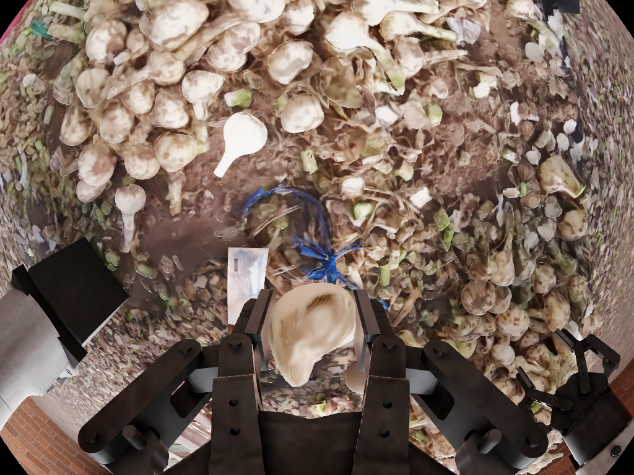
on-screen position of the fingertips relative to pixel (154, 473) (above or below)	Above
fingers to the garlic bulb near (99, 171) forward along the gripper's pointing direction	14.5 cm
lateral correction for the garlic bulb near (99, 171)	Left
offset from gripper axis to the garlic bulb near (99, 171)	27.2 cm left, 7.5 cm up
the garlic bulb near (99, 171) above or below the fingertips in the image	Above
